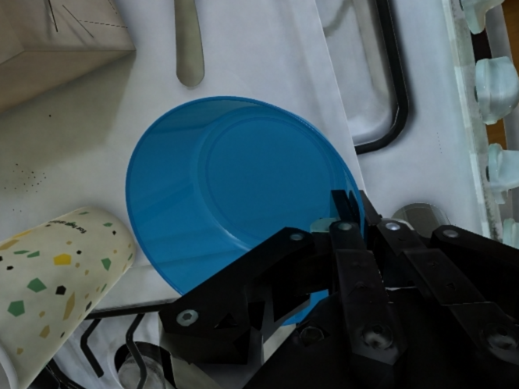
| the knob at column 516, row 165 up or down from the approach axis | down |
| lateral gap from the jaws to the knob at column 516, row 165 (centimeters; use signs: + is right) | 15.7 |
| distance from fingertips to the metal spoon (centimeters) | 13.3 |
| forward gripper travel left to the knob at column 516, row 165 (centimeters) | 10.2 |
